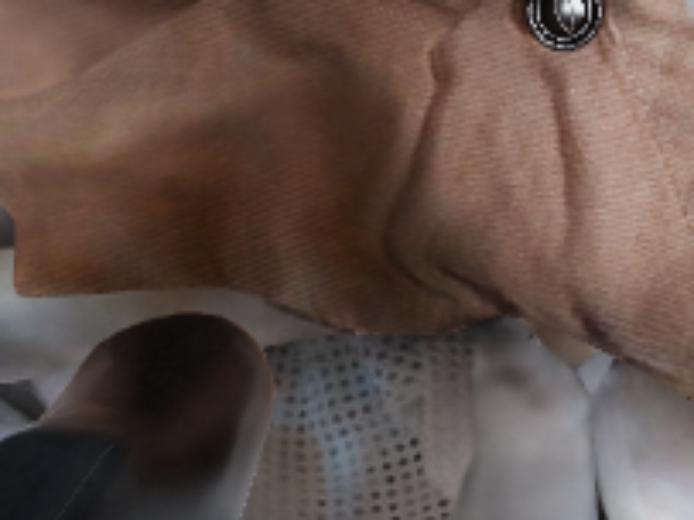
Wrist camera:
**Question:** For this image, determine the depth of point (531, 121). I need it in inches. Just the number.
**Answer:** 6.3

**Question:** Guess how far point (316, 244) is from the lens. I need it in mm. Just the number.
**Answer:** 177

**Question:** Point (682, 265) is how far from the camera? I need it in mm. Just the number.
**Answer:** 157

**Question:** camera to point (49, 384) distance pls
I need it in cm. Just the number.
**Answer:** 21.8

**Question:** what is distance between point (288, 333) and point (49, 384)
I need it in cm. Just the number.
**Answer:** 4.8

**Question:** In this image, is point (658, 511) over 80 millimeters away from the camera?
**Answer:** Yep.

